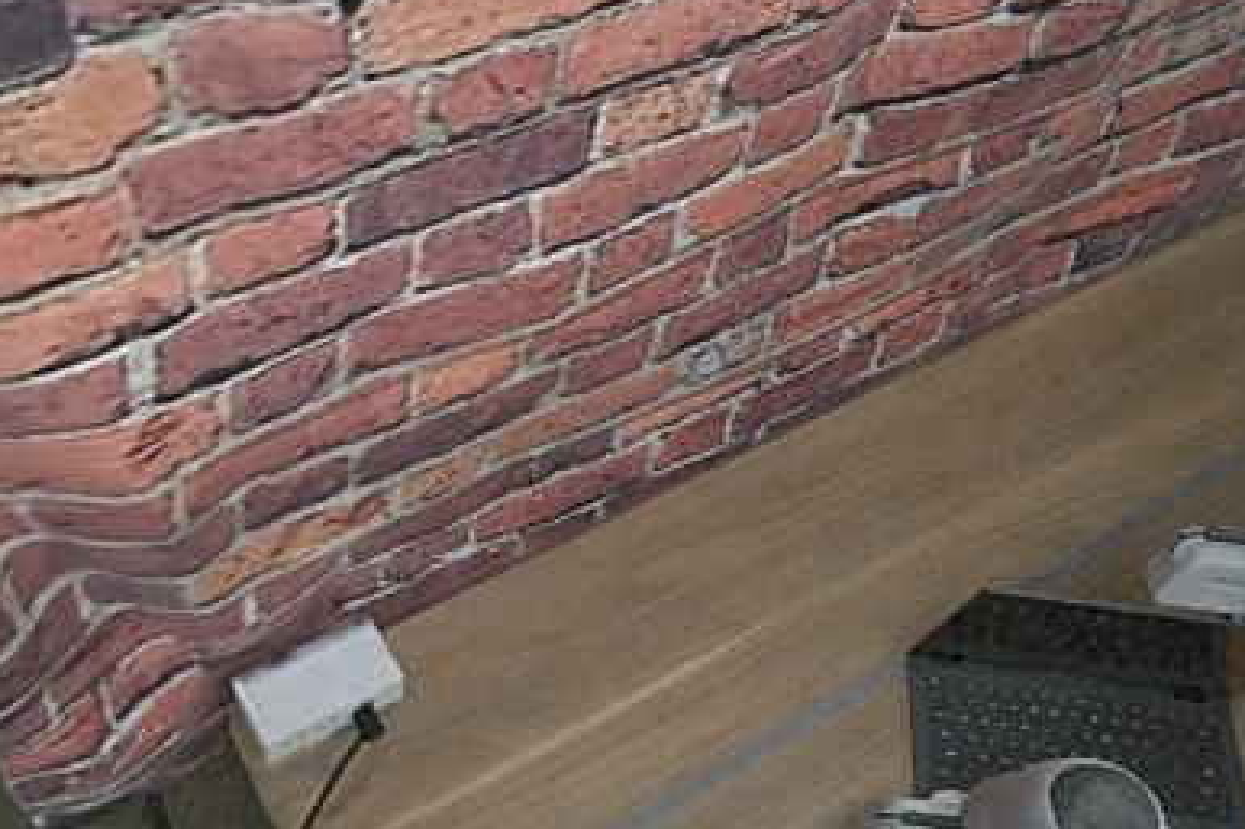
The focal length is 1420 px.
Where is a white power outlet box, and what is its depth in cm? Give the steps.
Pixel: (301, 714)
Edge pixels: (248, 722), (389, 651)
Size in the image = √((389 - 248)² + (722 - 651)²) = 158 px
Real size ≈ 14.1 cm
Depth = focal length × real size / size in the image = 1420 × 14.1 / 158 = 126.7 cm
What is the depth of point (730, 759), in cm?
129.3
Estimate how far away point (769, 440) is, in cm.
152.8
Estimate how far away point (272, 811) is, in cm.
124.8
